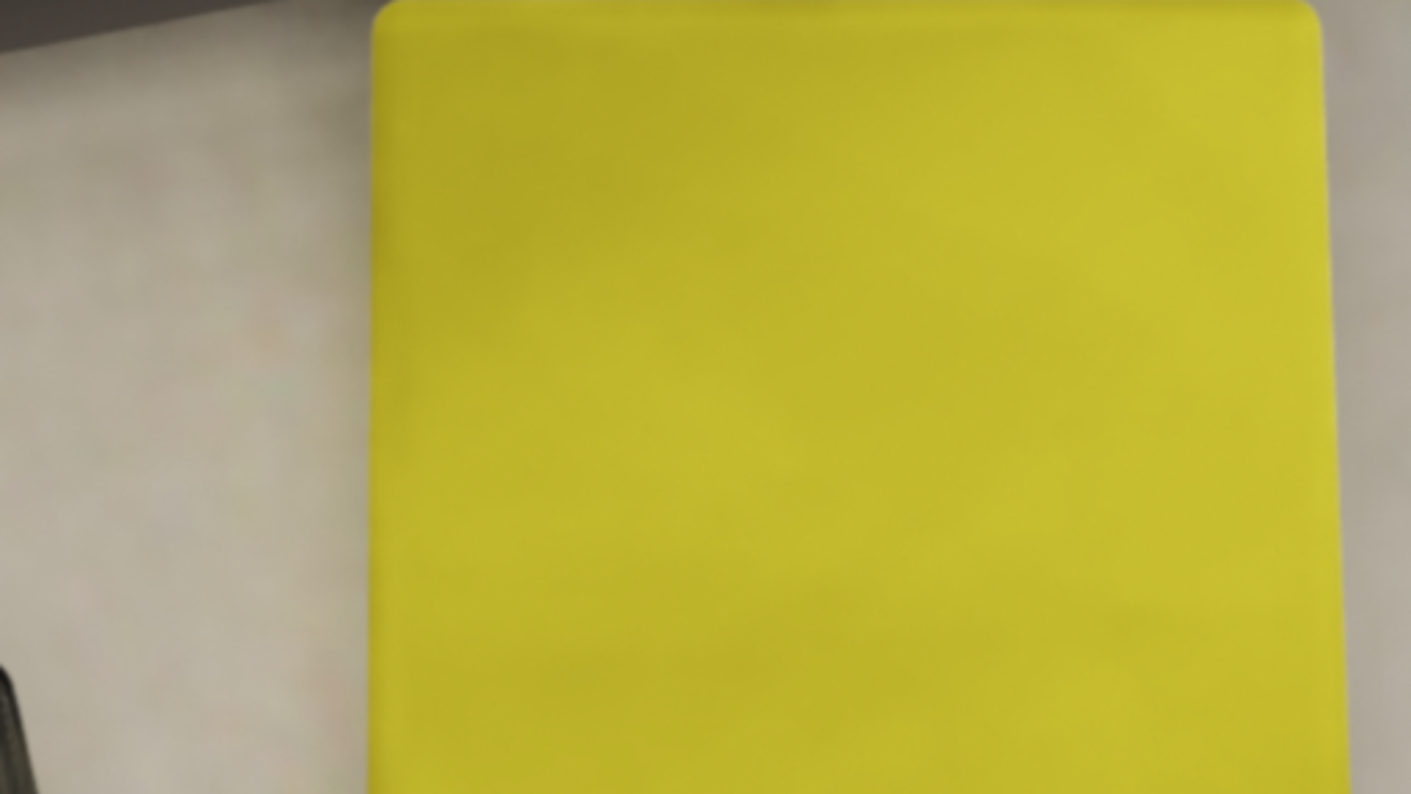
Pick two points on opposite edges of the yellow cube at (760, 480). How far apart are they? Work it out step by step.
True size ≈ 6.0 cm
Edges: (367, 483), (1338, 478)
Size in pixels = √((1338 - 367)² + (483 - 478)²) = 971 px
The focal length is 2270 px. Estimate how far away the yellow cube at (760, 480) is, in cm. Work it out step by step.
Depth = focal length · true size / size in pixels = 2270 · 6.0 / 971 = 14.0 cm
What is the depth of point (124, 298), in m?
0.20
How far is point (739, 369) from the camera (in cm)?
14.0
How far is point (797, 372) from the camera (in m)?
0.14
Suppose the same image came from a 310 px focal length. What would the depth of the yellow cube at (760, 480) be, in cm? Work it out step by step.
Depth = focal length · true size / size in pixels = 310 · 6.0 / 971 = 1.9 cm
